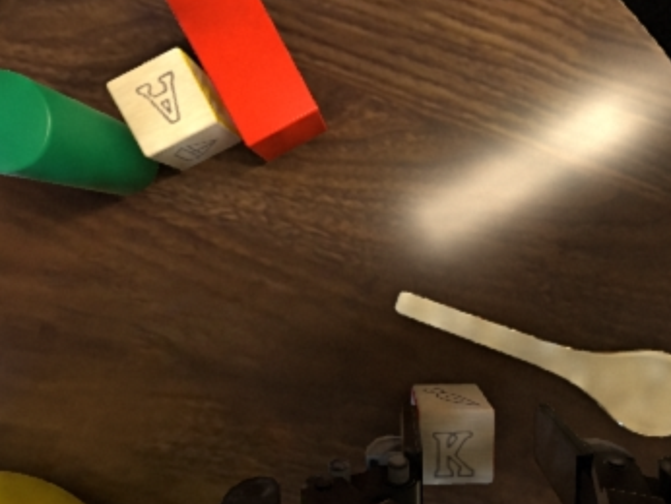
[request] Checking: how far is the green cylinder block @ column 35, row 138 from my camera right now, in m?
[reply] 0.132 metres
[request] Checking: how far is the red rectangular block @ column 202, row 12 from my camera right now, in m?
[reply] 0.157 metres
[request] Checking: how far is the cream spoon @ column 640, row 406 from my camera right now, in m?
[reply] 0.166 metres
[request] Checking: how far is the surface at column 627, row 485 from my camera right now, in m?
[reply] 0.093 metres
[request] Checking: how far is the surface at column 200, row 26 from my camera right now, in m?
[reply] 0.157 metres
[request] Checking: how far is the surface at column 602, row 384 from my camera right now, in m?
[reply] 0.165 metres
